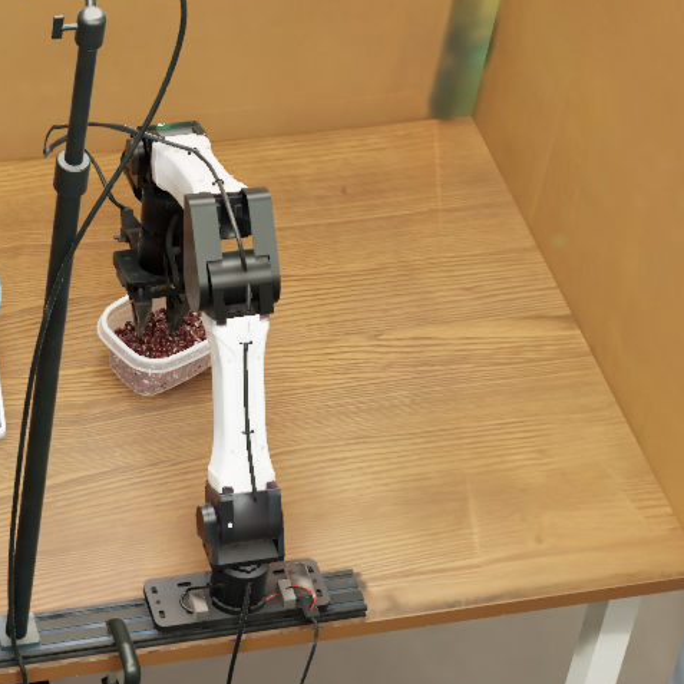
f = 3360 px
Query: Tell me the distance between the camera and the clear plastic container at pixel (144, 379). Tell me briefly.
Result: Depth: 392 cm.
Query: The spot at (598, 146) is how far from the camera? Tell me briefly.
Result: Estimated at 403 cm.
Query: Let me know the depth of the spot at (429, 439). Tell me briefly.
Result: 397 cm from the camera.
